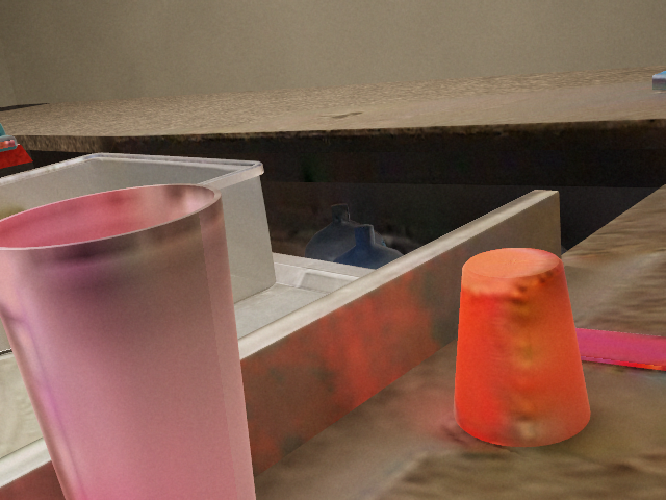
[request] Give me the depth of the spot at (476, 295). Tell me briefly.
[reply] Roughly 352 mm.
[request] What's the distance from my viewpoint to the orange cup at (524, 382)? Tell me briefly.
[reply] 347 mm.
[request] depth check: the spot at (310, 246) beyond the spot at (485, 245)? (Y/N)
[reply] Y.
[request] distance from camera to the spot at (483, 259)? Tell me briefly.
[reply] Maybe 370 mm.
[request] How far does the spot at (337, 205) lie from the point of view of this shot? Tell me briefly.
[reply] Depth: 2285 mm.
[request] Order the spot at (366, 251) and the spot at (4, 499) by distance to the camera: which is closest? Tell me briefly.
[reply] The spot at (4, 499), it seems.
